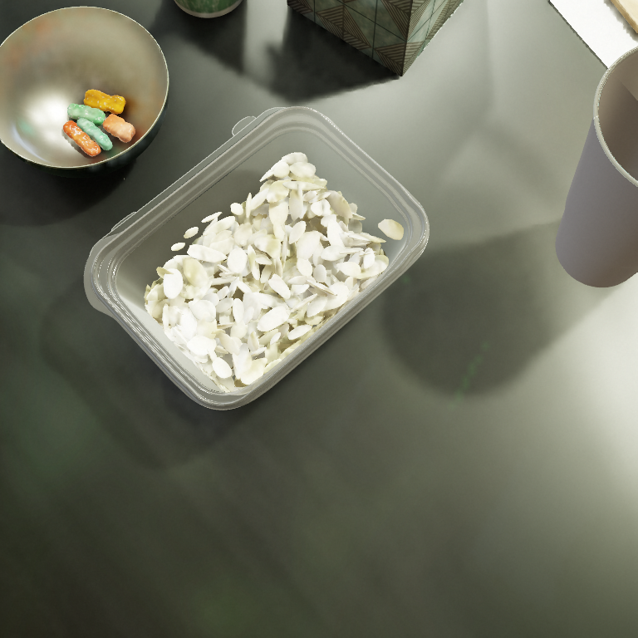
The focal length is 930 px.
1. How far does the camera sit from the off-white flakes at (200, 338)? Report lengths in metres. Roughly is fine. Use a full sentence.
The depth of the off-white flakes at (200, 338) is 0.58 metres.
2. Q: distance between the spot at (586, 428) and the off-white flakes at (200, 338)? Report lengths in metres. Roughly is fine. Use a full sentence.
distance from the spot at (586, 428) to the off-white flakes at (200, 338) is roughly 0.25 metres
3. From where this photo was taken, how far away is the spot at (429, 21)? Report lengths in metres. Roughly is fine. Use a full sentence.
The distance between the lens and the spot at (429, 21) is 0.65 metres.
